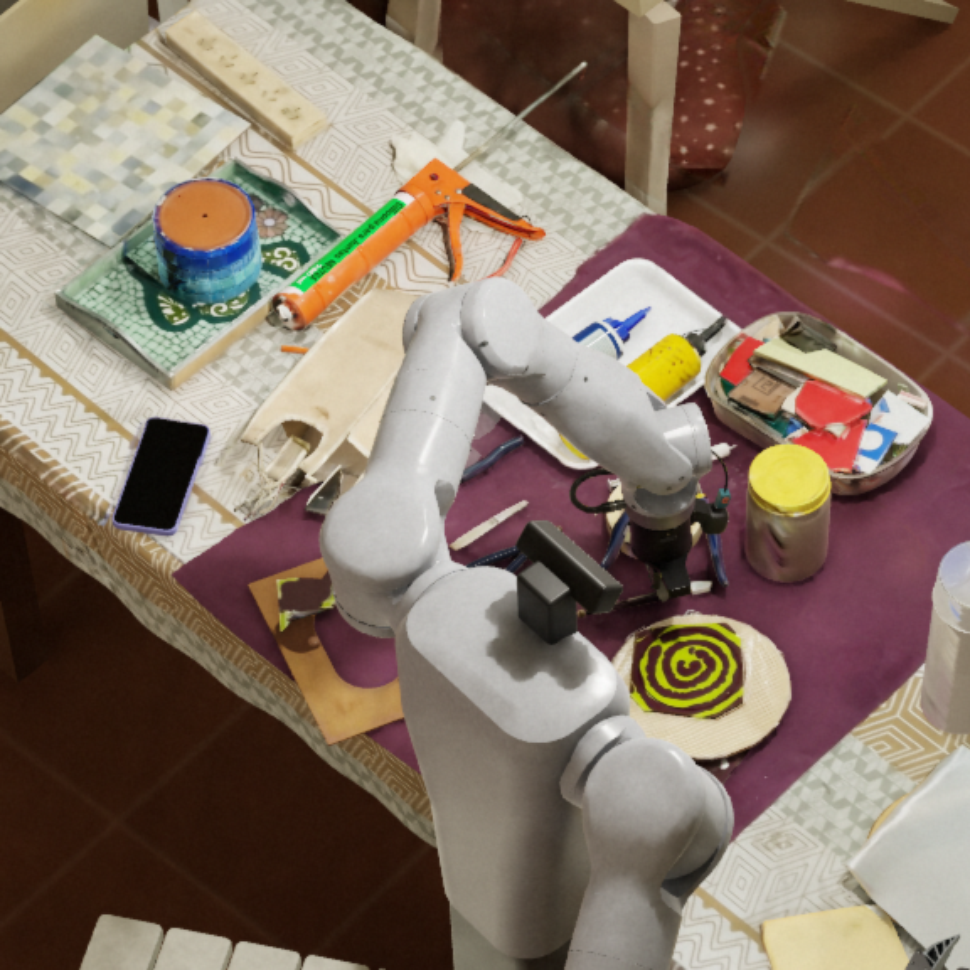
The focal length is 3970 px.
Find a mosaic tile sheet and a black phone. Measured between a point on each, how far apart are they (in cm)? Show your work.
Mosaic tile sheet: pixel (103, 96), depth ~ 488.4 cm
Black phone: pixel (169, 474), depth ~ 450.3 cm
Offset across the image ~ 48.2 cm
Depth offset = 488.4 - 450.3 = 38.1 cm
Straight-line distance = sqrt(offset across the image**2 + depth offset**2) = sqrt(48.2**2 + 38.1**2) = 61.4 cm
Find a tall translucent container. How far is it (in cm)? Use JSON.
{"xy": [954, 654], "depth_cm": 417.7}
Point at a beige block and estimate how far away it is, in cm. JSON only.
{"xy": [271, 105], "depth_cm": 485.2}
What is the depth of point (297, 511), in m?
4.482
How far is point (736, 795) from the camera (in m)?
4.238
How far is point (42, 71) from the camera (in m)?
5.603
